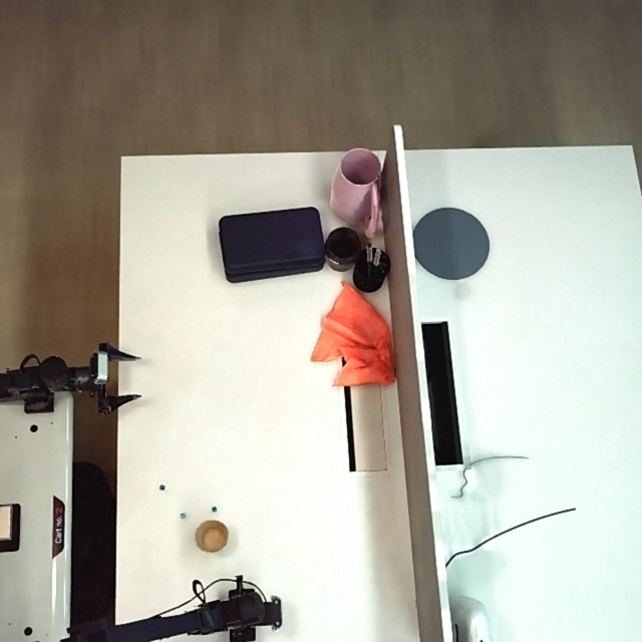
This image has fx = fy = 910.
1. Tell me if the brown paper cup near 209,531 is beyond 1.1 meters from the camera. (Y/N)
Y
2. What is the direct line distance between the dark case near 287,236 and the hatch cover near 368,456, in metres?
0.59 meters
3. How far into the scene is the orange cloth near 352,334, counting from the camera, in metres?
2.30 meters
4. Camera distance of the dark pot near 338,245, in metres?
2.41 meters
